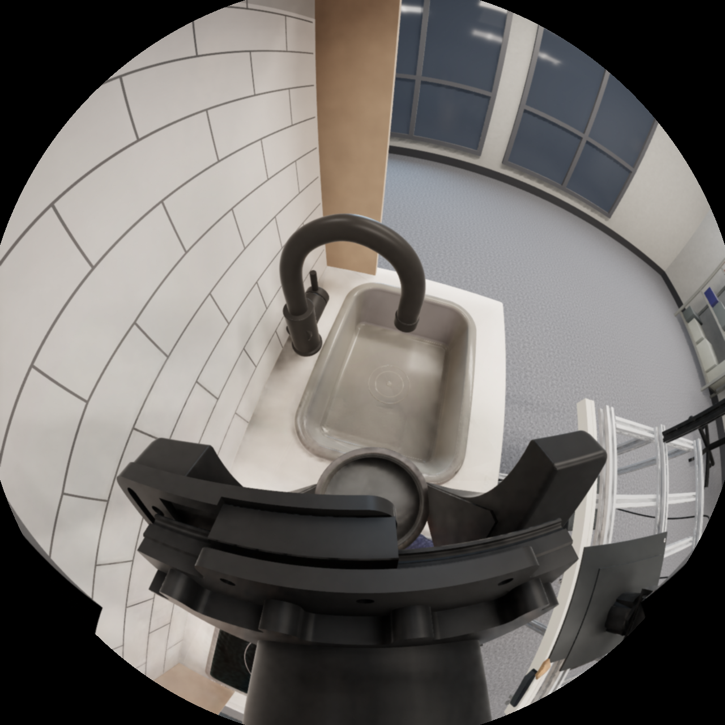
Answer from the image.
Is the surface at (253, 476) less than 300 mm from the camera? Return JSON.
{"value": true}
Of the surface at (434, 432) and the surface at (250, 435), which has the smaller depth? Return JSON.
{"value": "surface at (250, 435)"}
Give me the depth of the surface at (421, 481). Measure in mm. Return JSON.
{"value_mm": 134}
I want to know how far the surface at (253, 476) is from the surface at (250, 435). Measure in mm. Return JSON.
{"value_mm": 43}
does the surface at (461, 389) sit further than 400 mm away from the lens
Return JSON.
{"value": false}
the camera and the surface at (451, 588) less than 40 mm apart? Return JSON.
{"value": true}
